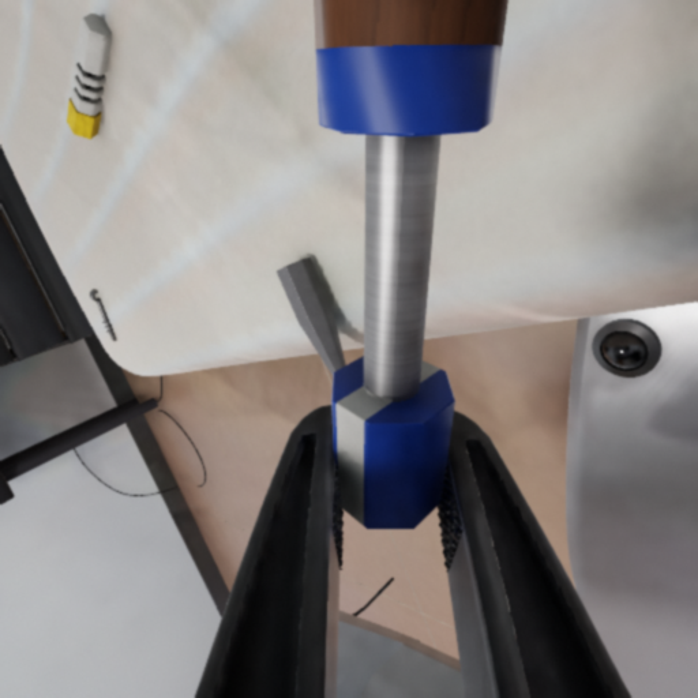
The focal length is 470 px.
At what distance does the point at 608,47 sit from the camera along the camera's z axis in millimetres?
130

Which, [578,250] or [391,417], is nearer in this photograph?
[391,417]

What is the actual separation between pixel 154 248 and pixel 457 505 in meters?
0.374

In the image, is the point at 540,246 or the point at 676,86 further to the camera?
the point at 540,246

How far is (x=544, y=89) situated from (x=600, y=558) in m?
0.405

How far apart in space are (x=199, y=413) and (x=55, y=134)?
55.25 inches

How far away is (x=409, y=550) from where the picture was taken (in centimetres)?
110.2

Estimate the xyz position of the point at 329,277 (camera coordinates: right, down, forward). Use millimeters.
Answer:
(-10, -38, 250)

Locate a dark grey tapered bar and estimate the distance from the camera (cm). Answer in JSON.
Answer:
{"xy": [321, 326], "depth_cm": 25.0}

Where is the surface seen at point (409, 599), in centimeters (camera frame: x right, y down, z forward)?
(15.3, 63.1, 119.2)

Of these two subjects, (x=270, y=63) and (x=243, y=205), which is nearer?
(x=270, y=63)

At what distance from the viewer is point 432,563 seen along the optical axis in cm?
105.6

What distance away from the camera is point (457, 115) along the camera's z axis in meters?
0.048

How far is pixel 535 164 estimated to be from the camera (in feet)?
0.511

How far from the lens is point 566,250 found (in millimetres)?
161

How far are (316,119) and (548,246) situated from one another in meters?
0.117

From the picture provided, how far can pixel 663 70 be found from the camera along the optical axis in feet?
0.407

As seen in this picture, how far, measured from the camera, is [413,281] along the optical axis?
0.204 ft
